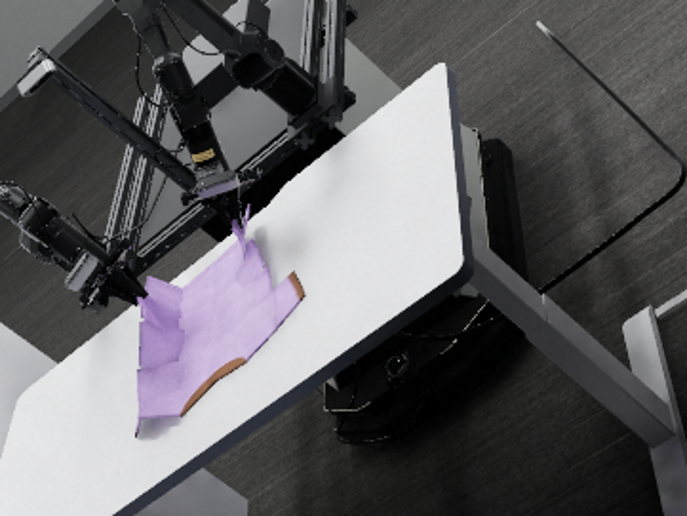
the spot at pixel x=598, y=372 further from lens than the spot at pixel x=632, y=315
Write 1 for yes and 0 for no.
0
the spot at pixel x=299, y=301 further from lens than the spot at pixel x=661, y=120
Write 1 for yes and 0 for no.
0
the spot at pixel x=341, y=417 further from lens than the spot at pixel x=151, y=326
Write 1 for yes and 0 for no.
1
Please determine how far apart the spot at pixel x=598, y=372 and the spot at pixel x=299, y=301 are. No need to be exact.
2ft.
